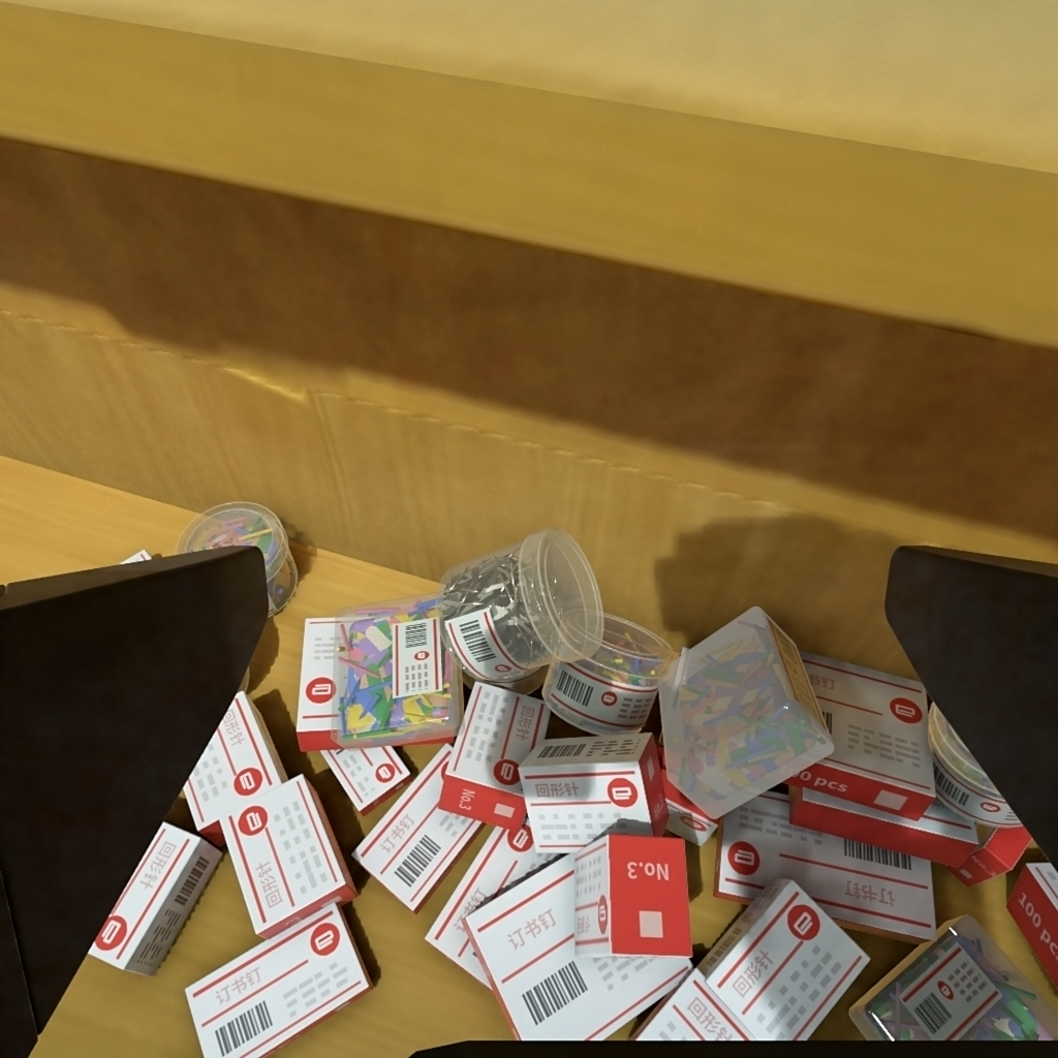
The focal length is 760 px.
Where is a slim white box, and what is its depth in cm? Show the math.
Location: (230, 1010)
Endpoints: (252, 948), (303, 1034)
Apparent size = sqrt((303 - 252)^2 + (1034 - 948)^2) = 100 px
Real size ≈ 3.8 cm
Depth = focal length * real size / apparent size = 760 * 3.8 / 100 = 28.9 cm
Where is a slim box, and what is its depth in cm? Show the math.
Location: (425, 832)
Endpoints: (397, 800), (462, 855)
Apparent size = sqrt((462 - 397)^2 + (855 - 800)^2) = 85 px
Real size ≈ 3.8 cm
Depth = focal length * real size / apparent size = 760 * 3.8 / 85 = 34.0 cm
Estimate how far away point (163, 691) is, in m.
0.08
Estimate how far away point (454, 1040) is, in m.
0.30
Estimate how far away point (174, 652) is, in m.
0.08
